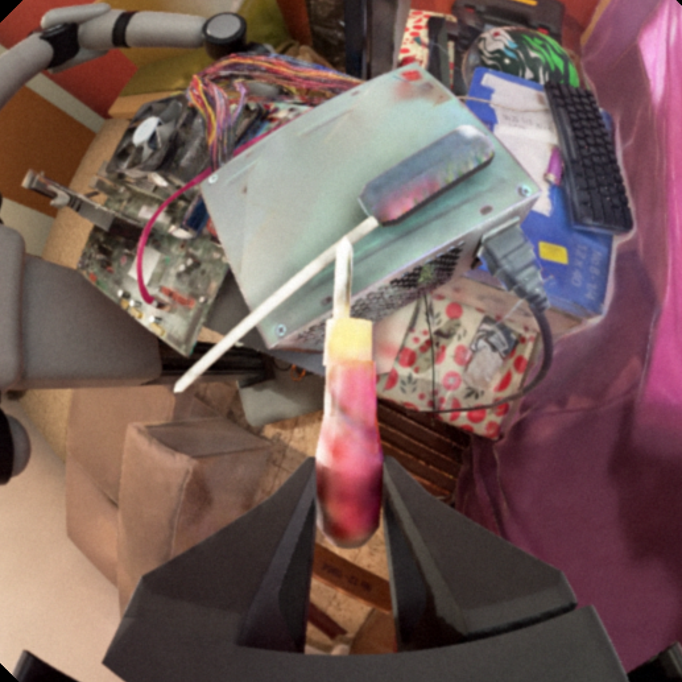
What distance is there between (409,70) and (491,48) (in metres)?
0.578

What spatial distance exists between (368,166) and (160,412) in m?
1.199

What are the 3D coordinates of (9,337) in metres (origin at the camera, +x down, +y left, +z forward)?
(-0.005, 0.352, 0.219)

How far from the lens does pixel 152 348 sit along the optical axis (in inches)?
19.51

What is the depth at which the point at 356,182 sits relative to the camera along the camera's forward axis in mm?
140

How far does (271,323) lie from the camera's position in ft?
0.472

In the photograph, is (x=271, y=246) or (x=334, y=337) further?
(x=271, y=246)

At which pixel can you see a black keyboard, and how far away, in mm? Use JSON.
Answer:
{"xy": [600, 209], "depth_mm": 330}

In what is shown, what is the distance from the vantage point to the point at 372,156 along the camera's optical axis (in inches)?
5.48

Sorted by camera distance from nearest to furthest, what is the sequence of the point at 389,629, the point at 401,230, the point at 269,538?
the point at 269,538
the point at 401,230
the point at 389,629

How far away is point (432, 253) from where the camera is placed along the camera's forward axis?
13.2 centimetres

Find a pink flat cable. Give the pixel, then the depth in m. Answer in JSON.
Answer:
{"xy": [158, 211], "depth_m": 0.200}

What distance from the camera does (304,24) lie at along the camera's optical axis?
810 mm

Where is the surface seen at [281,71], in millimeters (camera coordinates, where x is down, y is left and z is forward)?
(-178, 41, 162)

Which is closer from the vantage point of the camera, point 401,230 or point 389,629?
point 401,230

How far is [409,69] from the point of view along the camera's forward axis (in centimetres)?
13.9

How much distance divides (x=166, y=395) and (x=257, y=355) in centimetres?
37.6

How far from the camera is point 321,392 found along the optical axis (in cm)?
121.2

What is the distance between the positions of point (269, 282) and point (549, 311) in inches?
17.69
